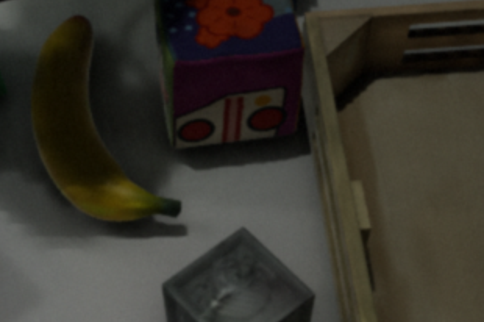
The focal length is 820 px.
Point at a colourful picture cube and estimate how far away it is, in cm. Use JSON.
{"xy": [208, 71], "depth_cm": 45.5}
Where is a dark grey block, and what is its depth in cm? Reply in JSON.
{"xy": [225, 307], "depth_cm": 39.5}
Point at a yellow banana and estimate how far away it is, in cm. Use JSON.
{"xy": [91, 182], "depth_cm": 46.7}
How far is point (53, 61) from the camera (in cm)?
51.2
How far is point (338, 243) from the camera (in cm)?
43.5
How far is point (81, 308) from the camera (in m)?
0.459
